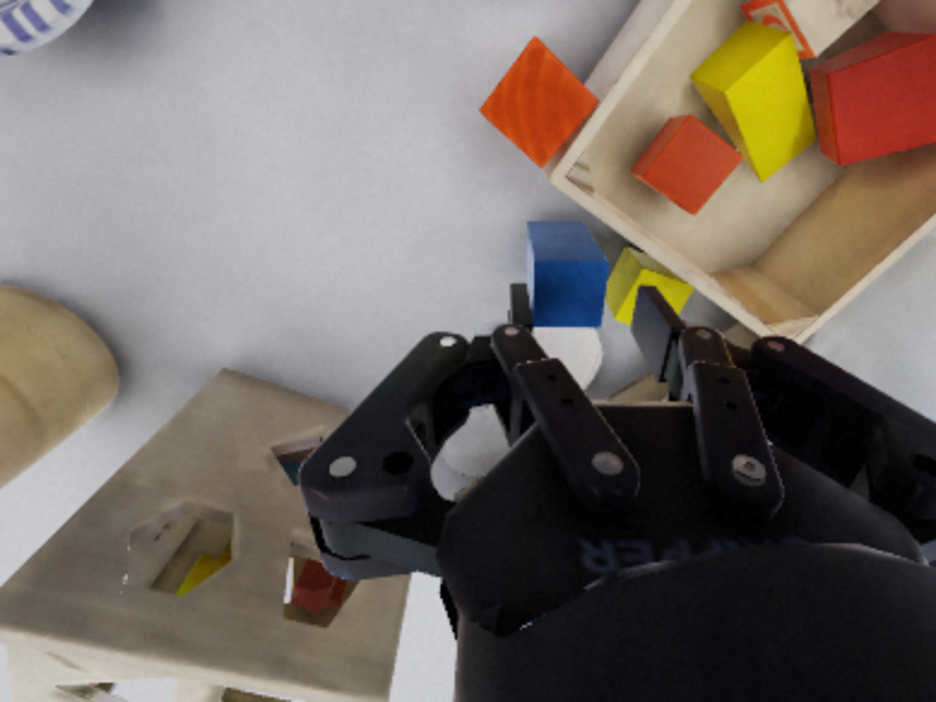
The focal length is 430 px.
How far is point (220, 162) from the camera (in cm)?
20.5
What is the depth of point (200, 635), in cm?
15.4
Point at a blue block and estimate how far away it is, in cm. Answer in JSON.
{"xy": [564, 299], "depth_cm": 17.4}
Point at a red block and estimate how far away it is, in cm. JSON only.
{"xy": [867, 78], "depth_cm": 16.4}
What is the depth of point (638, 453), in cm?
8.7
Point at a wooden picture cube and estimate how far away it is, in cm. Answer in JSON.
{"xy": [814, 6], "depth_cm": 15.3}
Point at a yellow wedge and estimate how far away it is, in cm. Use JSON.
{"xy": [766, 66], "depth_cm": 16.7}
